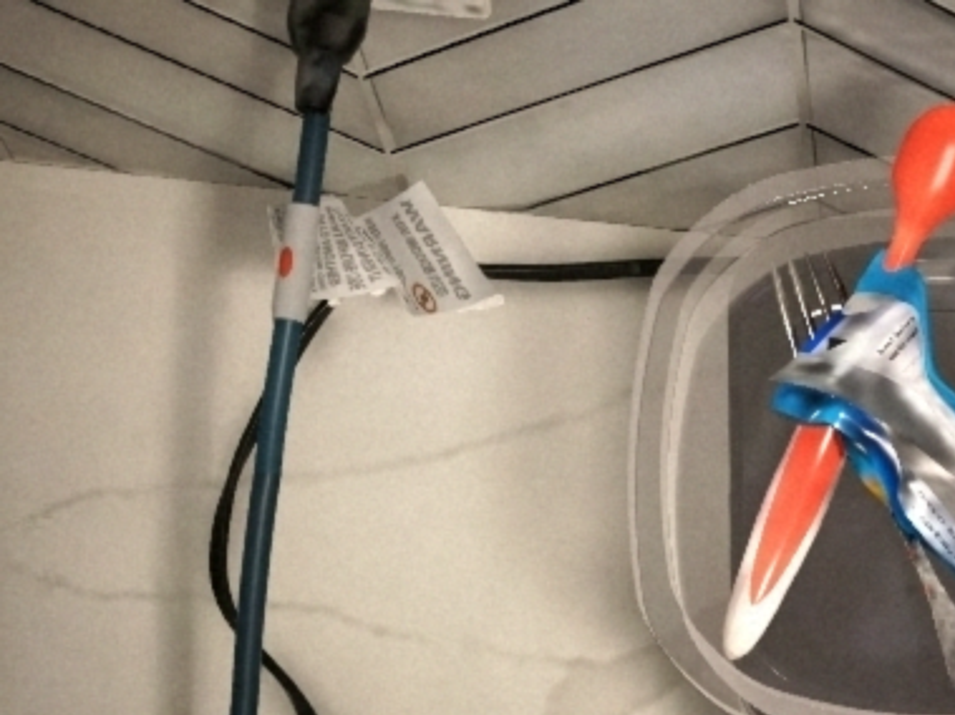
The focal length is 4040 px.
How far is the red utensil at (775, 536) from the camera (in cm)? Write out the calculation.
Actual size ≈ 1.7 cm
Endpoints: (753, 527), (808, 551)
Size in pixels = √((808 - 753)² + (551 - 527)²) = 60 px
Depth = focal length · actual size / size in pixels = 4040 · 1.7 / 60 = 114.5 cm
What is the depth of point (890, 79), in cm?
129.3
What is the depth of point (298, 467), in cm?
142.8
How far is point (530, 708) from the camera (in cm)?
139.2
